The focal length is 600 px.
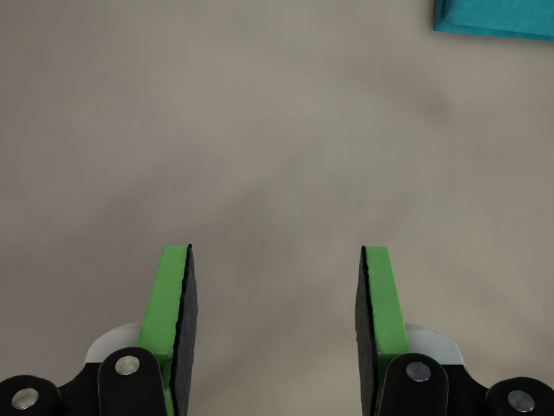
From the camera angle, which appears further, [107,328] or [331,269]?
[331,269]

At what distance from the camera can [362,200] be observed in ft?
0.850

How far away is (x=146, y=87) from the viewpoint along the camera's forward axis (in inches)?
8.64

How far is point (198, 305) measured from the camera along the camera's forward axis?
25.1 cm

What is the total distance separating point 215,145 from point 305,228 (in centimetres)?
5.3

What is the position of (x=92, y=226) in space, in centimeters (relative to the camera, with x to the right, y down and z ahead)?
(-7.0, 0.7, 22.8)

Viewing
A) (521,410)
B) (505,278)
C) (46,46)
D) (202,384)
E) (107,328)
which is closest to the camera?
(521,410)

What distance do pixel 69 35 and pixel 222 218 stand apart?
0.088m

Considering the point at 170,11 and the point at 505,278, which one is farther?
the point at 505,278

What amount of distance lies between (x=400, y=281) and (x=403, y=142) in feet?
0.212

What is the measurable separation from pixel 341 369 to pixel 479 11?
0.548 feet

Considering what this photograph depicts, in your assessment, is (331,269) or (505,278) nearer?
(331,269)

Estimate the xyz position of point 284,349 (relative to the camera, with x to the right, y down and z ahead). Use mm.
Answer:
(4, 63, 269)

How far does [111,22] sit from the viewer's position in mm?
210

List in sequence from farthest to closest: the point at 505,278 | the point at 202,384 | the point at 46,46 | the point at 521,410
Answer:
the point at 505,278
the point at 202,384
the point at 46,46
the point at 521,410

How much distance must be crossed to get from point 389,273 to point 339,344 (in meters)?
0.142

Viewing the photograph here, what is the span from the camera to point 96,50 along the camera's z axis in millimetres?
211

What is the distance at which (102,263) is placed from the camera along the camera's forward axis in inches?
9.20

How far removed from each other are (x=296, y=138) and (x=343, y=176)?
1.07 inches

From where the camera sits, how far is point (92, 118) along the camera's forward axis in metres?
0.217

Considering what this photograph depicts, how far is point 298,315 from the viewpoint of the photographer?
0.266 m

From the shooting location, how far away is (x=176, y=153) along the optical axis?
0.230 meters

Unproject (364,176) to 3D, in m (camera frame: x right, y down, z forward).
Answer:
(0.037, -0.014, 0.256)
